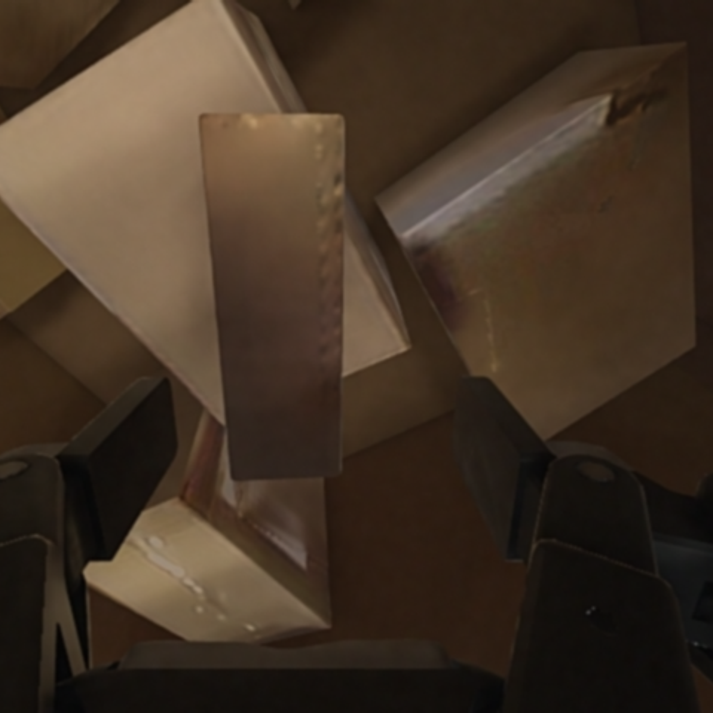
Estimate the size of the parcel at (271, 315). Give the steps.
Actual size ≈ 12.9 cm
Edges: (271, 114), (271, 479)
Apparent size = 479 − 114 = 365 px
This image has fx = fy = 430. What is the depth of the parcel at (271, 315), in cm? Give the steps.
Depth = focal length × actual size / apparent size = 430 × 12.9 / 365 = 15.2 cm
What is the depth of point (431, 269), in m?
0.29
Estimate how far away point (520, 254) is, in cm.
28.8
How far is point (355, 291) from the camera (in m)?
0.25
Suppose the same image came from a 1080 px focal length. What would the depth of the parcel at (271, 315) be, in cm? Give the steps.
Depth = focal length × actual size / apparent size = 1080 × 12.9 / 365 = 38.2 cm
